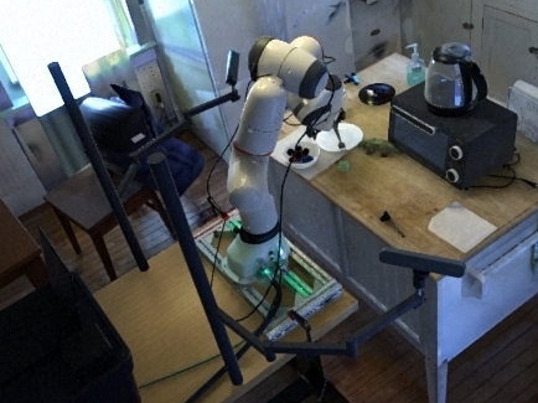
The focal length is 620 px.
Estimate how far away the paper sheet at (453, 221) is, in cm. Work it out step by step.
Real size ≈ 16.0 cm
Endpoints: (439, 212), (480, 240)
Size in pixels = √((480 - 439)² + (240 - 212)²) = 50 px
Depth = focal length · real size / size in pixels = 620 · 16.0 / 50 = 198.4 cm
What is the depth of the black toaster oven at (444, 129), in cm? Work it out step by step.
Real size ≈ 43.1 cm
Endpoints: (390, 102), (509, 162)
Size in pixels = √((509 - 390)² + (162 - 102)²) = 133 px
Depth = focal length · real size / size in pixels = 620 · 43.1 / 133 = 200.9 cm
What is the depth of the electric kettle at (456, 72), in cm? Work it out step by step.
Real size ≈ 22.7 cm
Endpoints: (456, 43), (456, 116)
Size in pixels = 116 - 43 = 73 px
Depth = focal length · real size / size in pixels = 620 · 22.7 / 73 = 192.8 cm
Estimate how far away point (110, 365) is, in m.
1.55
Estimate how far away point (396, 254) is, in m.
1.30
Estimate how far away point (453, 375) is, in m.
2.52
